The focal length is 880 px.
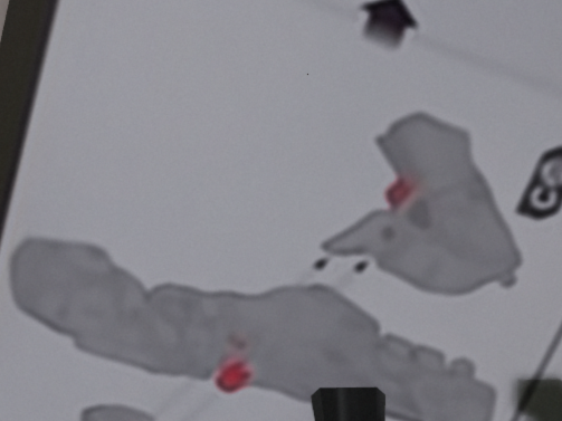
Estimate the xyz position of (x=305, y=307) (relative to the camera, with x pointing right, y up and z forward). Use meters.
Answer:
(0.004, -0.014, 0.129)

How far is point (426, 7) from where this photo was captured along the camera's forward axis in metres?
0.11

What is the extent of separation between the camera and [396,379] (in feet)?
0.44

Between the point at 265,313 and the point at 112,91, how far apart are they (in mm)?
39

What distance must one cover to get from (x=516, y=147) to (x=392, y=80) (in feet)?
0.06

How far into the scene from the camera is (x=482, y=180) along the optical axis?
121 millimetres

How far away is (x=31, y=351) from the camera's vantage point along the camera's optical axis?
134 millimetres

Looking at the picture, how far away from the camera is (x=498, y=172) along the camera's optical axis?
121mm

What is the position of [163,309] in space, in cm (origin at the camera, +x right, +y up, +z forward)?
(-1.7, -1.5, 13.1)

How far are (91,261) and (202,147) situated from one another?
2.4cm

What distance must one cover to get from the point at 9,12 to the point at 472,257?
72 mm

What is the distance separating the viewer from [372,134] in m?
0.12

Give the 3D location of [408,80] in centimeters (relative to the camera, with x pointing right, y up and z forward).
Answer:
(1.7, 1.7, 11.7)

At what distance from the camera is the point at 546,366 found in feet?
0.43

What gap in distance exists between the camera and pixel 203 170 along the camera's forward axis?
0.402 feet

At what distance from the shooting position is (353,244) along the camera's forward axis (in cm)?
12.6

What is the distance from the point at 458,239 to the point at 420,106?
20 millimetres
